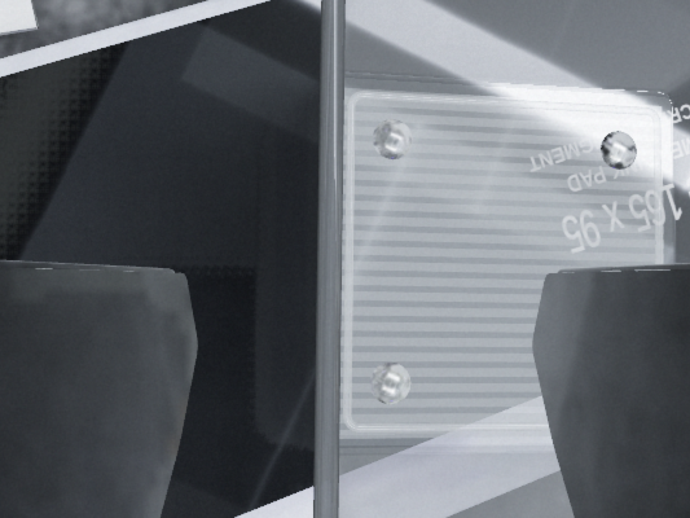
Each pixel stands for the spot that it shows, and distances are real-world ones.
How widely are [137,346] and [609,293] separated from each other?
1.56 inches

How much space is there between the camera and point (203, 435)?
0.563ft

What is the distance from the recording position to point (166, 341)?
0.266 ft

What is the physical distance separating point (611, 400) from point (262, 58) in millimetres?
129

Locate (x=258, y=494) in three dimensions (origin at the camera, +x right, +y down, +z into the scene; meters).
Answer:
(-0.018, 0.048, 0.172)

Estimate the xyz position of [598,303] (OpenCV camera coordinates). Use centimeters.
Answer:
(2.2, 0.4, 7.1)

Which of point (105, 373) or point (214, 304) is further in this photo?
point (214, 304)

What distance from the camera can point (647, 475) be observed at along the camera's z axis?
62 mm

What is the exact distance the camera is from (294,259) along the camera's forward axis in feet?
0.580

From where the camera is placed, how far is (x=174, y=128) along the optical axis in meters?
0.175

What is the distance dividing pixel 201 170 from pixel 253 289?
27 mm

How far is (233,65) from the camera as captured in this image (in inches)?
7.01

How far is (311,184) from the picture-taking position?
17.9cm

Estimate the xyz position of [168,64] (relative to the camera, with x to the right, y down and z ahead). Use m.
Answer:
(-0.037, -0.041, 0.176)

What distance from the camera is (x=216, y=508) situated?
17.1 cm

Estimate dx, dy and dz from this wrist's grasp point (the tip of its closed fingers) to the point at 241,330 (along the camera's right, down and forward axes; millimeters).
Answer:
(-24, 10, 80)

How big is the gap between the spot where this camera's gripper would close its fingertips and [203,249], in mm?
87

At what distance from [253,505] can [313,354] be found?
33mm

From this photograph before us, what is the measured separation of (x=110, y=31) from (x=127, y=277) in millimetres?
121

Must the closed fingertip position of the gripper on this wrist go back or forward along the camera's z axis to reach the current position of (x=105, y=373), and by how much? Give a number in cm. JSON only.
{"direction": "back", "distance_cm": 3.0}

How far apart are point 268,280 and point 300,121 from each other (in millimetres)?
35

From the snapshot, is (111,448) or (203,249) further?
(203,249)

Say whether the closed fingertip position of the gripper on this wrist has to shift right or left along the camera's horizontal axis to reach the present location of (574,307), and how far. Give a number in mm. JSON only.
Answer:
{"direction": "right", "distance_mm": 19}

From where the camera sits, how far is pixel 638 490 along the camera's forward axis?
64 millimetres

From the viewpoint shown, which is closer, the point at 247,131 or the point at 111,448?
the point at 111,448
